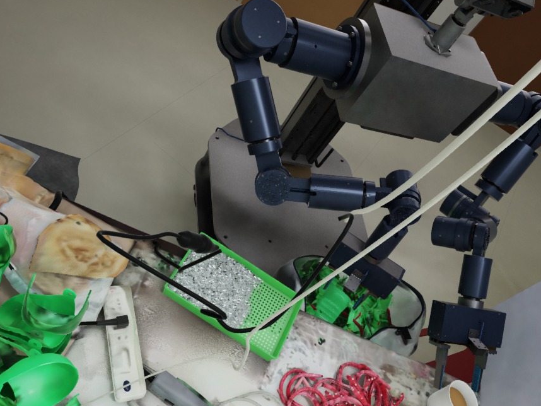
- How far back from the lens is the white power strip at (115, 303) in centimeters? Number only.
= 90.7
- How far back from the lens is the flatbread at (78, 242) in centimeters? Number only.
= 87.6
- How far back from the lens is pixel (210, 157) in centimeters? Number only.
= 162.7
